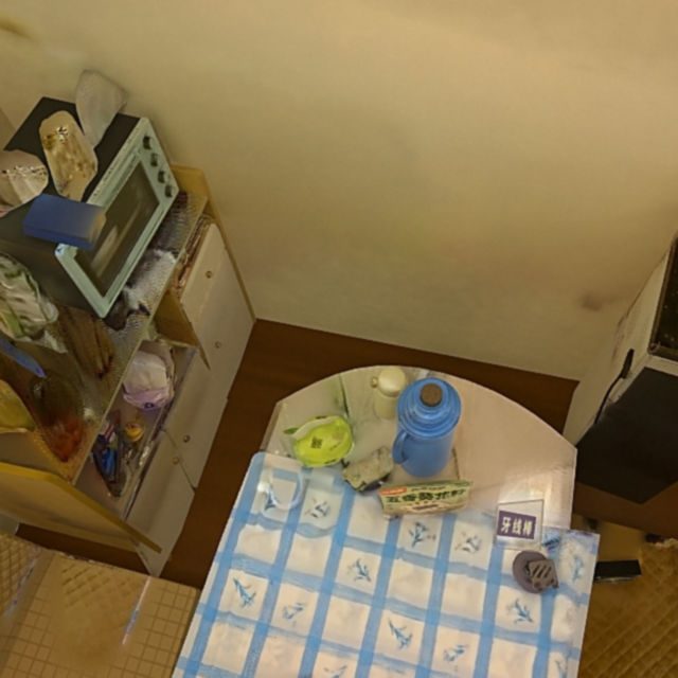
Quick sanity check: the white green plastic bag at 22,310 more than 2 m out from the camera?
nope
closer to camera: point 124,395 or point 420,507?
point 420,507
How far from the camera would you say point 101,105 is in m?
1.64 m
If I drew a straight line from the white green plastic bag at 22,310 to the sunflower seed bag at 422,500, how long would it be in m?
1.07 m
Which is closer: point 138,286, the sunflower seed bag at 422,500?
the sunflower seed bag at 422,500
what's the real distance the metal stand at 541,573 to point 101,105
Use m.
1.48 m
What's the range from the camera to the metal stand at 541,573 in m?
1.42 m
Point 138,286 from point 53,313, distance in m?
0.23 m
